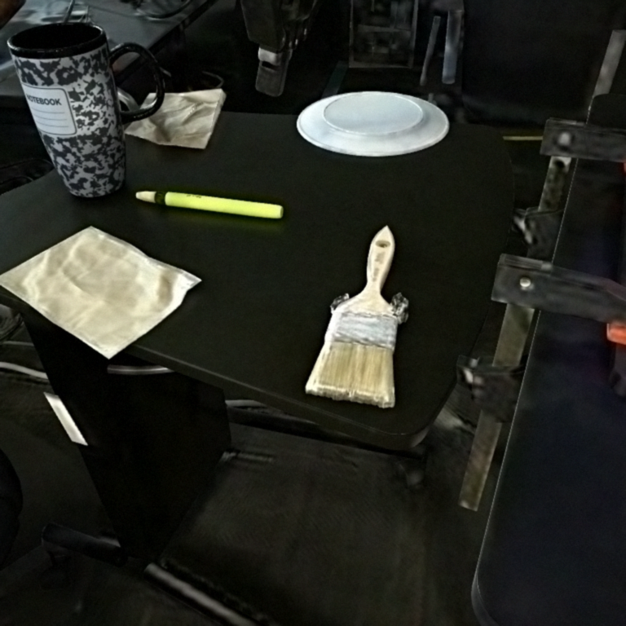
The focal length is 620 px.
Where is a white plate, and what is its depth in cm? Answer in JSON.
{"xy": [337, 116], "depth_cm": 77.7}
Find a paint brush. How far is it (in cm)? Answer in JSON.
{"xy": [354, 347], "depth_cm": 46.0}
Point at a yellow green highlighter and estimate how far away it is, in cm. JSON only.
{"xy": [218, 203], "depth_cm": 62.4}
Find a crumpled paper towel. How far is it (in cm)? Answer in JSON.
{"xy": [174, 117], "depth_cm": 80.0}
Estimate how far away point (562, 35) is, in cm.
211.5
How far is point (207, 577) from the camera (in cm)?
105.5
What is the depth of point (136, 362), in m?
0.813
